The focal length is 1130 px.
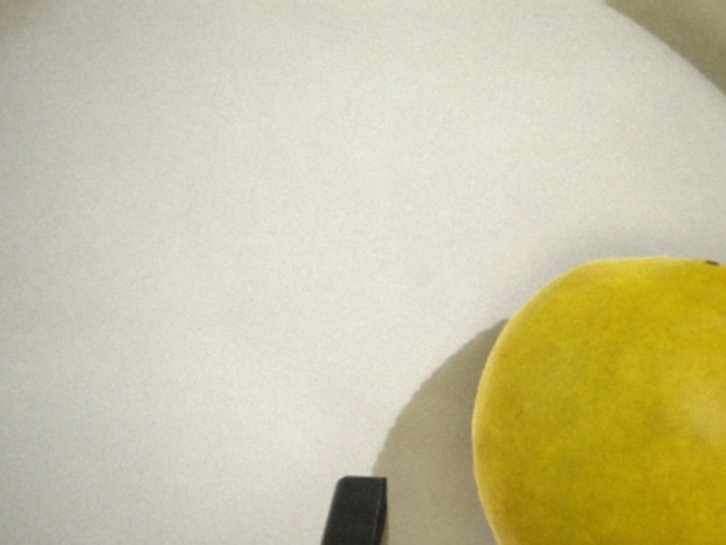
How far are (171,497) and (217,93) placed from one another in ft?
0.30

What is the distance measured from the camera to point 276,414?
248 millimetres

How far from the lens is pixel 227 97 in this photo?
0.774ft

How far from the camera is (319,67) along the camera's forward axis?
23.3 cm

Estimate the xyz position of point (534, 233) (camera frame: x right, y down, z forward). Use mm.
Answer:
(36, -8, 235)

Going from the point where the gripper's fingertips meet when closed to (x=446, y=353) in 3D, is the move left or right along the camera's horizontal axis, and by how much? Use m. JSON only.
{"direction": "left", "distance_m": 0.030}

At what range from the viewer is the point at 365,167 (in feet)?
0.77

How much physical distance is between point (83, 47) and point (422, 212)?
0.08m

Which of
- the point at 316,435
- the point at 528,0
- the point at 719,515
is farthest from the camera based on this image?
the point at 316,435

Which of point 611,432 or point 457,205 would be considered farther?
point 457,205

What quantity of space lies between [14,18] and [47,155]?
29 millimetres

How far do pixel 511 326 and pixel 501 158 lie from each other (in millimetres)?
44

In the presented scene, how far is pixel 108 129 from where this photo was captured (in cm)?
24.0

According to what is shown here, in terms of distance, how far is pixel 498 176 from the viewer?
0.765 feet

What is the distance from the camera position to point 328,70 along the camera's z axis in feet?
0.76

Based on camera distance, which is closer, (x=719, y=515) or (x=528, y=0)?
(x=719, y=515)

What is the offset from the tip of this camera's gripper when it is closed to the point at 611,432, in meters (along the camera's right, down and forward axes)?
(-0.009, -0.011, 0.007)

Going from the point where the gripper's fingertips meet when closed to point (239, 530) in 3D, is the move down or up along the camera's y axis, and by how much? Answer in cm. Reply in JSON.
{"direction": "down", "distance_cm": 2.2}

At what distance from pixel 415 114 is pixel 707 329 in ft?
0.26

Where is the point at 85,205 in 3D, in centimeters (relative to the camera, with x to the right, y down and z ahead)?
(-5.9, -1.4, 24.4)

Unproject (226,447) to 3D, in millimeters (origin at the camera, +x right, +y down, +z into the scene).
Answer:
(-30, 39, 251)

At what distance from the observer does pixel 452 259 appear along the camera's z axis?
23.7cm

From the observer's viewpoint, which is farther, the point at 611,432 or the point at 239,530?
the point at 239,530

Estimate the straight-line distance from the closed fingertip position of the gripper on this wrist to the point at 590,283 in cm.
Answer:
4.3

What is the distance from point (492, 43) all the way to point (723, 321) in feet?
0.26

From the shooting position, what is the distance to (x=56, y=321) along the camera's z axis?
0.25 metres

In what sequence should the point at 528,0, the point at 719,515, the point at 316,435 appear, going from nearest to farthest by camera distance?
the point at 719,515 → the point at 528,0 → the point at 316,435
